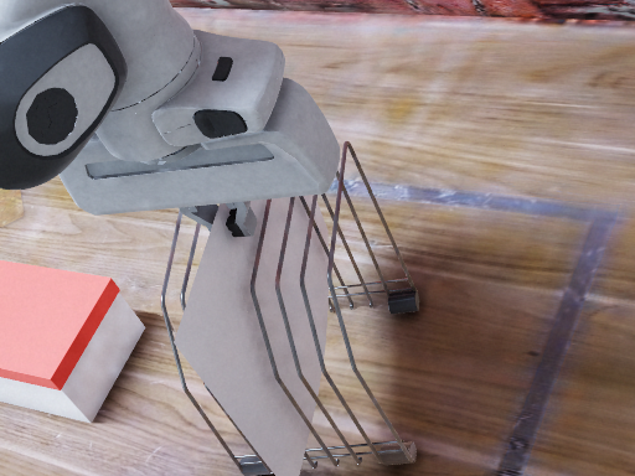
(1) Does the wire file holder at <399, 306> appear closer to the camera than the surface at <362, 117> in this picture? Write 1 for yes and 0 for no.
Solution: 1
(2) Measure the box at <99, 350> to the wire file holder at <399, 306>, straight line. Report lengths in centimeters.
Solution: 28.8
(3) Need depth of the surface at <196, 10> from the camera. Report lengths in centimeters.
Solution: 147.5
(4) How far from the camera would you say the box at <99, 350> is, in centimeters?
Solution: 108.4
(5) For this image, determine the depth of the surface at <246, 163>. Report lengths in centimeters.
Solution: 75.3
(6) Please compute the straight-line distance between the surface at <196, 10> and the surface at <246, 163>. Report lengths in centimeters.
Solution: 77.0
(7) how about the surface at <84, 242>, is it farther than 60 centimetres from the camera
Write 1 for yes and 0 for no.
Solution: 1
